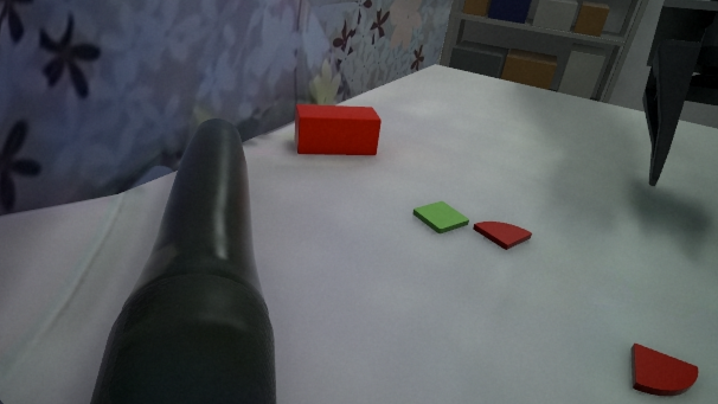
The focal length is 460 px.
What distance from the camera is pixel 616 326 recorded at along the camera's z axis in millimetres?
219

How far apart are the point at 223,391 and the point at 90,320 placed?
0.323ft

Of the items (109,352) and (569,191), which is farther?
(569,191)

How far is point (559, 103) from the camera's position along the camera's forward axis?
0.549 metres

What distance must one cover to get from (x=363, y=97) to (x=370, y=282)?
297 mm

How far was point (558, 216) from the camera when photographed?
0.307m

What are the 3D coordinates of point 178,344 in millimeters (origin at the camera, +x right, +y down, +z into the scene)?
(-46, 36, 117)

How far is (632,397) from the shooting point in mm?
184

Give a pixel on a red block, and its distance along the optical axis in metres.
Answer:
(347, 129), 0.340 metres

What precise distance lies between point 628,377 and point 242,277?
16.3 cm

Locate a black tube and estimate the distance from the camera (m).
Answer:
[203,236], 0.167 m

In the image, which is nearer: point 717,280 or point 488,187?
point 717,280

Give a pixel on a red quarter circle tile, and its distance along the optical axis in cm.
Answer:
[661,377], 18.9 cm

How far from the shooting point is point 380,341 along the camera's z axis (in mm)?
194

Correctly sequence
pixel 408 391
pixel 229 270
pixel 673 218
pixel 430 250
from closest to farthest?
pixel 229 270, pixel 408 391, pixel 430 250, pixel 673 218

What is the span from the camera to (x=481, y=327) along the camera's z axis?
0.683 ft

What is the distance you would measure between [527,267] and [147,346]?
7.86 inches

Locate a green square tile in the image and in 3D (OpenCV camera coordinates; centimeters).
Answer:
(438, 217), at (4.8, 0.9, 27.9)

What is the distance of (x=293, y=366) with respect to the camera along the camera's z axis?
17.7 centimetres

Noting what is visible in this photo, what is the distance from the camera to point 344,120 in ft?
1.102

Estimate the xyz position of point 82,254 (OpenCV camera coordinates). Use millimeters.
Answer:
(-125, 24, 207)
